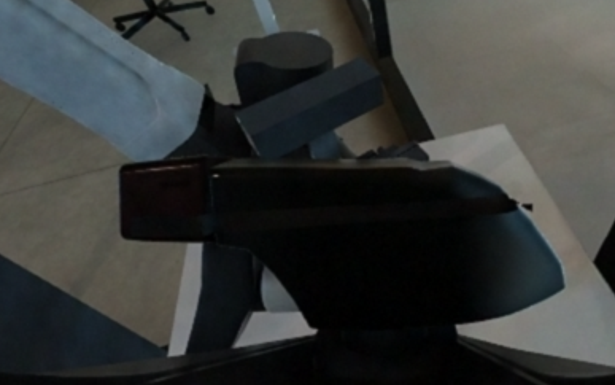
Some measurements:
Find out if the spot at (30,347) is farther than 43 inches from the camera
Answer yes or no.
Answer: No
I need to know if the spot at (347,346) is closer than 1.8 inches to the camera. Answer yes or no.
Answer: No
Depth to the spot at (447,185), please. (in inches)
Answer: 2.6
